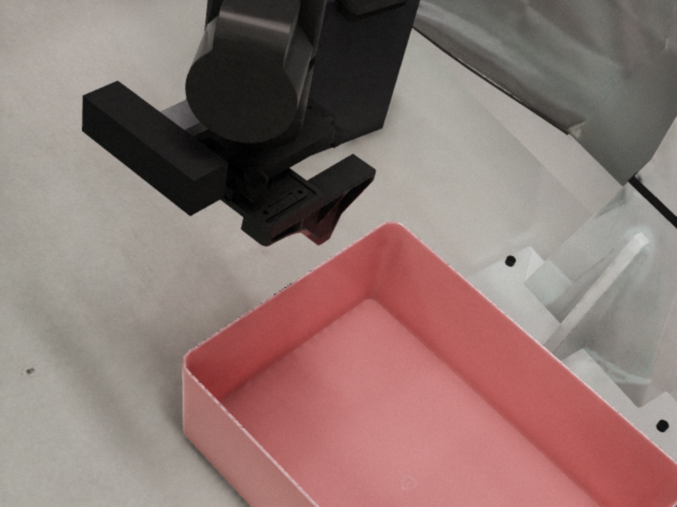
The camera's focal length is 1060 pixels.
What is the distance between the surface at <301, 42> and the surface at <271, 93>, measured point to point?
A: 10 mm B: 19 mm C: 72 mm D: 37 mm
D
So how far away from us is the surface at <143, 54> in this picture?
A: 599 mm B: 1125 mm C: 2111 mm
B
How far is the surface at <143, 54> away from the surface at <118, 471>?
A: 289 mm B: 488 mm C: 171 mm D: 824 mm
B
Find the depth of the surface at <118, 471>.
A: 822 mm B: 427 mm C: 221 mm
A
Find the distance between the surface at <502, 395> and the surface at <272, 173>.
A: 211 mm B: 367 mm
B
